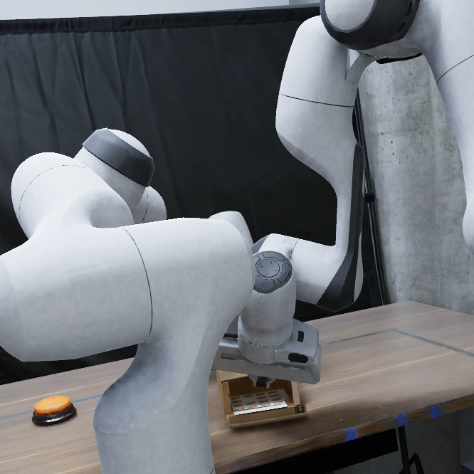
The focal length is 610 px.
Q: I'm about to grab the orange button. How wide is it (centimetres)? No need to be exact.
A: 8 cm
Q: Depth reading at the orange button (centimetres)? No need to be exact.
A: 122 cm
